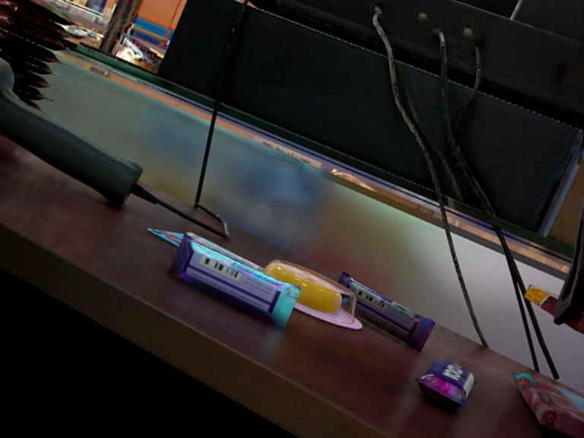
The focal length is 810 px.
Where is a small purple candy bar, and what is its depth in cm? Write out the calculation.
Location: (453, 377)
Edge pixels: (425, 371), (468, 393)
Apparent size = √((468 − 425)² + (393 − 371)²) = 48 px
Physical size ≈ 2.5 cm
Depth = focal length × physical size / apparent size = 810 × 2.5 / 48 = 42.2 cm
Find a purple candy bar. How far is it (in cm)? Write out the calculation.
Location: (185, 261)
Edge pixels: (175, 253), (292, 307)
Apparent size = √((292 − 175)² + (307 − 253)²) = 129 px
Physical size ≈ 7.2 cm
Depth = focal length × physical size / apparent size = 810 × 7.2 / 129 = 45.2 cm
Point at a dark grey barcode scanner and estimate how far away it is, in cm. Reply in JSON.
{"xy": [52, 138], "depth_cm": 58.1}
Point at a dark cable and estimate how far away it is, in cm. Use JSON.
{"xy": [242, 7], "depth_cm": 79.8}
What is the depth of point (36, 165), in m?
0.63
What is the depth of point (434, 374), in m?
0.42
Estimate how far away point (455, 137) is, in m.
0.72
